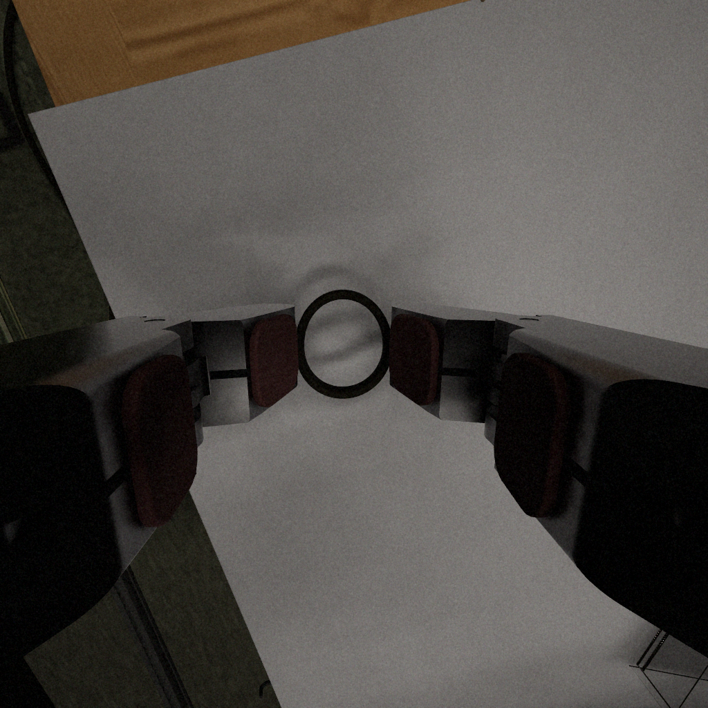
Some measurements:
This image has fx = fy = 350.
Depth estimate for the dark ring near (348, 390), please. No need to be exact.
0.16 m
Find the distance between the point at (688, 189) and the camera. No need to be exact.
0.17 m
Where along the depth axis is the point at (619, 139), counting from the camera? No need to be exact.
0.17 m
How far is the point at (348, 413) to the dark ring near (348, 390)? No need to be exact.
0.04 m
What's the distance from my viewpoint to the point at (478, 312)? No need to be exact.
0.12 m
